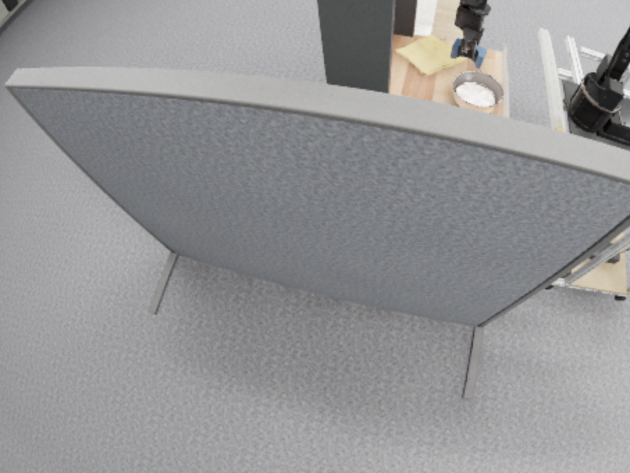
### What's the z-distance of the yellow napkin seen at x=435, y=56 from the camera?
I'd say 27.1 inches.

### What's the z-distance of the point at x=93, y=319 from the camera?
I'd say 47.6 inches.

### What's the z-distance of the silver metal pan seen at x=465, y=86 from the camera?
I'd say 25.8 inches.

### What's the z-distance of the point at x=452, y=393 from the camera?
I'd say 38.7 inches.

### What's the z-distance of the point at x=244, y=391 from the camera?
I'd say 41.8 inches.

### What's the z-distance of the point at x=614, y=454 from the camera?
I'd say 31.3 inches.

